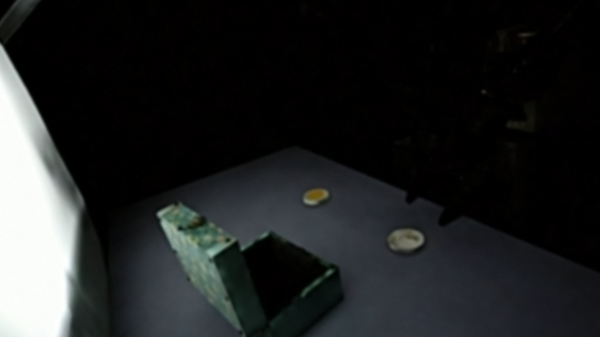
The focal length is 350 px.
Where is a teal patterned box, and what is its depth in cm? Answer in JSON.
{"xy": [266, 275], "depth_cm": 56.9}
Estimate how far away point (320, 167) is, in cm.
95.6
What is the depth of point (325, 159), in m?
1.005
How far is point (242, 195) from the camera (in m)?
0.887
